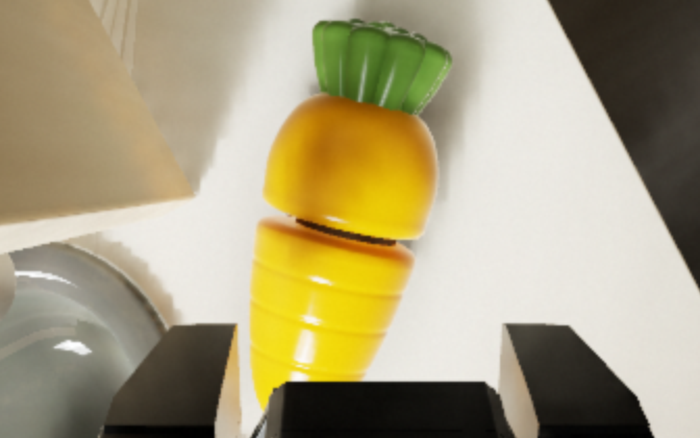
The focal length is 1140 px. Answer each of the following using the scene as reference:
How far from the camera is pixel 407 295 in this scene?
27.3 centimetres

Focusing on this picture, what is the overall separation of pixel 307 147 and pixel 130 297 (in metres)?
0.061

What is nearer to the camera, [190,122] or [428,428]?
[428,428]

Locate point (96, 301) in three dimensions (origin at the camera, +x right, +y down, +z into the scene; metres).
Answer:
(-0.059, 0.019, 0.266)

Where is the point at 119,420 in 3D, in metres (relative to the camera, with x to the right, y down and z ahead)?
(-0.035, 0.030, 0.170)

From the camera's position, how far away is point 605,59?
32.75 inches

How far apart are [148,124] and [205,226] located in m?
0.030

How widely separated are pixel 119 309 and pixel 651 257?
127 millimetres

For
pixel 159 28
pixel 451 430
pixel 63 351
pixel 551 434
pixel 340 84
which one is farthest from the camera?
pixel 63 351

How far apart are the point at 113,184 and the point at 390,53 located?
0.268 ft

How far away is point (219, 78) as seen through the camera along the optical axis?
0.886ft

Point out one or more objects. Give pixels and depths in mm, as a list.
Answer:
- orange carrot (348, 272): 236 mm

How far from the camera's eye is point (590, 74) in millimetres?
832

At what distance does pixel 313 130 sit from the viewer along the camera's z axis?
237mm

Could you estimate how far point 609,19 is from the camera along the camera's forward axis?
83.1 cm

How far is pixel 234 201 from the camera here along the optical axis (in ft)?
0.890

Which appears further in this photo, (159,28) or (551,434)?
(159,28)

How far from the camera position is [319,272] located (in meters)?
0.236
